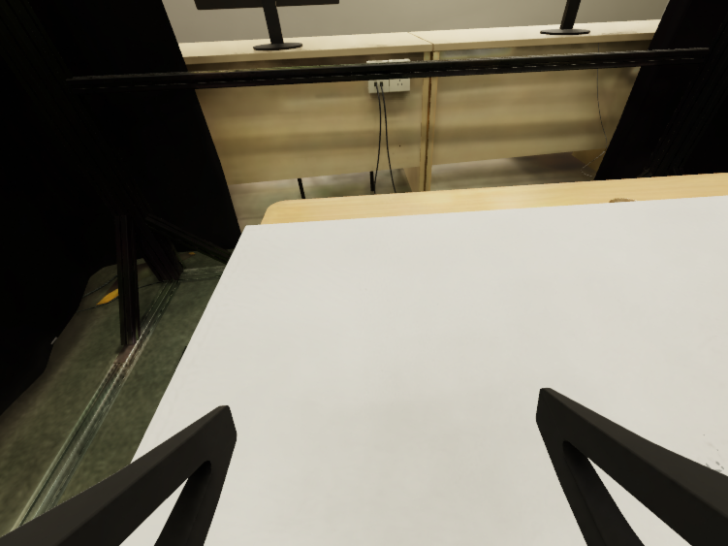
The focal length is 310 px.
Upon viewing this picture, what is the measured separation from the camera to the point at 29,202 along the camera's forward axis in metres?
1.128

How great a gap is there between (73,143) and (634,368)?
1356mm

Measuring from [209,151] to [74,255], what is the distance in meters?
0.744

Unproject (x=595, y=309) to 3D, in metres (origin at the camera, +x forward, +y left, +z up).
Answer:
(0.272, -0.216, -0.033)

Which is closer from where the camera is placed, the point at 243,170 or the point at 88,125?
the point at 88,125

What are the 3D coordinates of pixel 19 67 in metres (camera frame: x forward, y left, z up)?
(0.826, 0.859, 0.522)

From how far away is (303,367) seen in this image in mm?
259

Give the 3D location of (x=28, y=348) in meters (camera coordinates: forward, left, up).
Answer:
(1.047, 1.021, -0.227)

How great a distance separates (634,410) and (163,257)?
141.6 centimetres

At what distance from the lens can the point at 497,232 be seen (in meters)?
0.370

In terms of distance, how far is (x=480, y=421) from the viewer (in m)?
0.214

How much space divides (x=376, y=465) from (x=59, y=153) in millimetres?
1504

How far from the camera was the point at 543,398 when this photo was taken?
0.095 meters

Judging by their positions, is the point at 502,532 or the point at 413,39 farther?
the point at 413,39

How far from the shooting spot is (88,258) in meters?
1.386

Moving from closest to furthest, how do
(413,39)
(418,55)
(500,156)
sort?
(418,55)
(413,39)
(500,156)

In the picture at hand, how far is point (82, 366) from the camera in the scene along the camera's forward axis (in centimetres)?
110.6

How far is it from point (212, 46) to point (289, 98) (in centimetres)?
51.6

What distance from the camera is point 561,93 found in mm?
1295

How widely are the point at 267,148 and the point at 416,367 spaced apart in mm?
1417

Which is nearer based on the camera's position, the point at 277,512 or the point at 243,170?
the point at 277,512

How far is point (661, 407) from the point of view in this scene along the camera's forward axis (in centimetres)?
20.6

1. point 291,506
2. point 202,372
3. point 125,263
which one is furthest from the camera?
point 125,263
